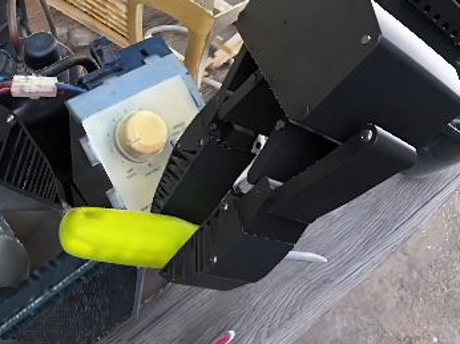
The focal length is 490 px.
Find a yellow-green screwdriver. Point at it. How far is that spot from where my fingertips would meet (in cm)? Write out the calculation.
Where the fingertips would meet: pixel (34, 276), depth ~ 17.7 cm
Yellow-green screwdriver: pixel (138, 234), depth ~ 21.6 cm
Forward = object depth - fingertip depth = 21.6 - 17.7 = 3.9 cm
Right of the fingertips ~ 3.4 cm
Down from the fingertips ~ -1.7 cm
Distance = sqrt(forward**2 + right**2 + down**2) = sqrt(3.9**2 + 3.4**2 + (-1.7)**2) = 5.4 cm
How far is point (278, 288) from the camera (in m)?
0.567
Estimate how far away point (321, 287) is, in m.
0.579
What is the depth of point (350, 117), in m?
0.151
